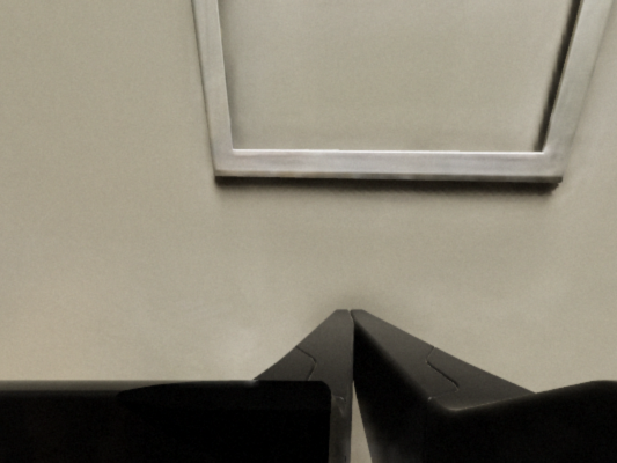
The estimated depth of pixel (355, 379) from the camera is 6.9 cm.
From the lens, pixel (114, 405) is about 1.4 cm away.
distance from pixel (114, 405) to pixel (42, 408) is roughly 0.3 cm
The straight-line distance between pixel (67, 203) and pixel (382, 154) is 9.4 cm.
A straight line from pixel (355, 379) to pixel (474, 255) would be 4.6 cm long.
